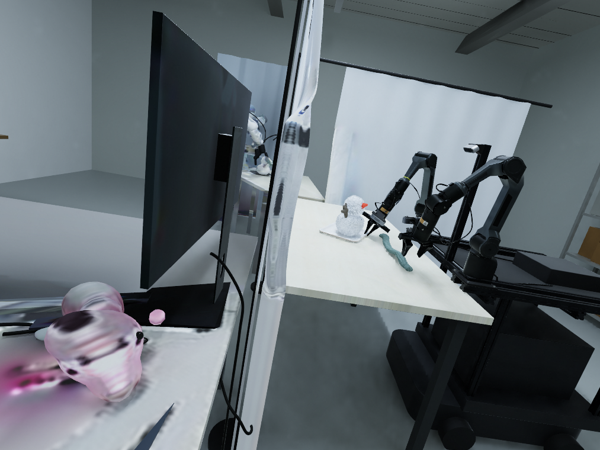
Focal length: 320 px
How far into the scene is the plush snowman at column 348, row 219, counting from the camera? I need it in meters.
1.51

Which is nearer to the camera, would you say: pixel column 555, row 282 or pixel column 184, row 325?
pixel column 184, row 325

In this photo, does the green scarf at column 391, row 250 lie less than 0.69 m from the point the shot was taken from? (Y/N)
N

